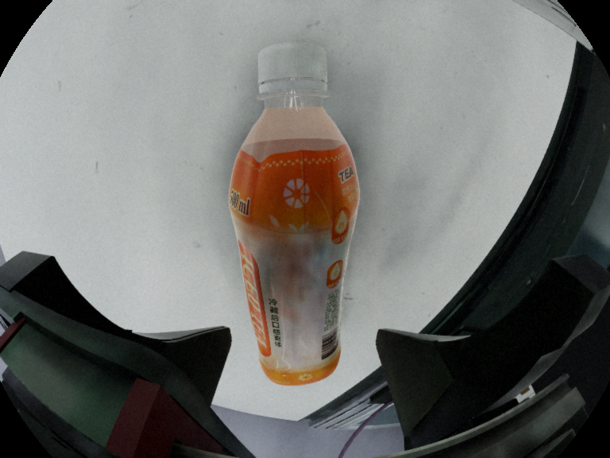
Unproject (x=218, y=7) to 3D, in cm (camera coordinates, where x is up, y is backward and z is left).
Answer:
(13.3, -8.9, 5.2)

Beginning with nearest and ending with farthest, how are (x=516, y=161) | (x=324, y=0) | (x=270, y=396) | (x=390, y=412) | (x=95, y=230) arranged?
(x=324, y=0) < (x=516, y=161) < (x=95, y=230) < (x=270, y=396) < (x=390, y=412)

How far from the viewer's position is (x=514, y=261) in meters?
0.173

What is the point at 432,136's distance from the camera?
13.0cm

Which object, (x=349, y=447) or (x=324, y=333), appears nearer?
(x=324, y=333)

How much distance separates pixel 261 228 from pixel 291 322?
0.194ft

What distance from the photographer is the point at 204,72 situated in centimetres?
11.0

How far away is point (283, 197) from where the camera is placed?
0.266 ft

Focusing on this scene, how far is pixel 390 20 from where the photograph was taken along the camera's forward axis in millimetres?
95

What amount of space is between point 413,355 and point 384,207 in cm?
10.0

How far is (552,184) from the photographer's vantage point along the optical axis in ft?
0.456

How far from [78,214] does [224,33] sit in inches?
8.03

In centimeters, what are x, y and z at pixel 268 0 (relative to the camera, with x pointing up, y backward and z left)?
(13.4, -9.0, 2.1)

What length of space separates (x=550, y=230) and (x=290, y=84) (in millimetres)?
292

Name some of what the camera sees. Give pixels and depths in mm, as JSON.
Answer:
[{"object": "orange bottle", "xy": [305, 248], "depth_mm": 93}]

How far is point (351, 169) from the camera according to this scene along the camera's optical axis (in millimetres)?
99

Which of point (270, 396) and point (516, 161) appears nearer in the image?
point (516, 161)

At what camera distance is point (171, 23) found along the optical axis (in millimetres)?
90
